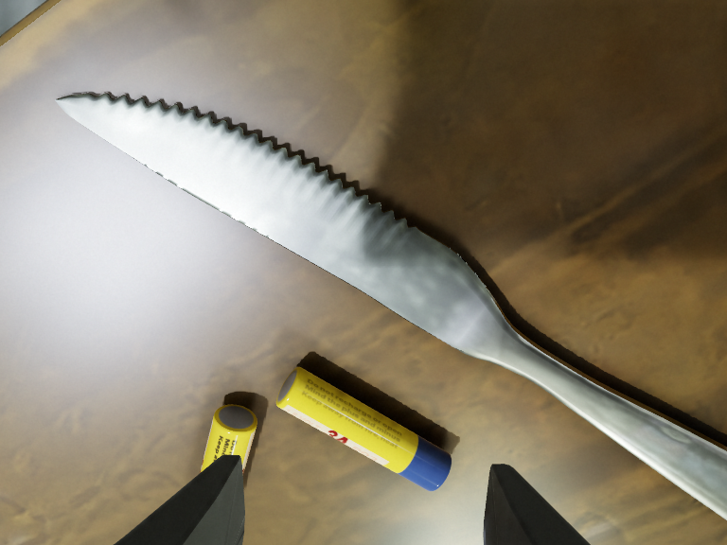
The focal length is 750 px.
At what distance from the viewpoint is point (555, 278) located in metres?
0.162

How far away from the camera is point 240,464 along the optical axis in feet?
0.370

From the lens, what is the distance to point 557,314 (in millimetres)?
166

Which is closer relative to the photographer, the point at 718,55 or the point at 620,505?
the point at 718,55

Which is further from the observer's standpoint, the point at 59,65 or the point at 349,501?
the point at 349,501

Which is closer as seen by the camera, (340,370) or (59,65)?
(59,65)

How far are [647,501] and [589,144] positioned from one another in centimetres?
9.6

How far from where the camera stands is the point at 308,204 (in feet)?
0.502

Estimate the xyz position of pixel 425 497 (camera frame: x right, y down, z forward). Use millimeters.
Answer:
(16, 57, 189)

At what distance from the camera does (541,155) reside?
15.1 centimetres

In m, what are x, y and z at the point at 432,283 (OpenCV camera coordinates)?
(0.015, 0.002, 0.160)

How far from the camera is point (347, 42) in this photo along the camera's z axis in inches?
5.57

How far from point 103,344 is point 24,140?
49mm

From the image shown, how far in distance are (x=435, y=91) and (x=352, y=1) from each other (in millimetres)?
23

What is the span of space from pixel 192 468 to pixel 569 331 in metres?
0.097

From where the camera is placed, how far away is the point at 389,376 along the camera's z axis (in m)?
0.174

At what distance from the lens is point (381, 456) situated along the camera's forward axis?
6.73 inches
